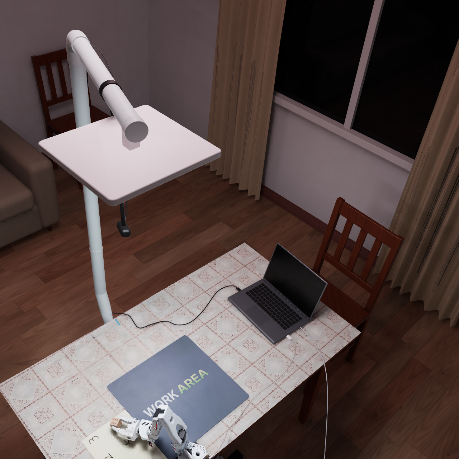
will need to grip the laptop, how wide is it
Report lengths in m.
0.35
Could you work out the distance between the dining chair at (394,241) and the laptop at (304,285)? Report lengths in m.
0.57
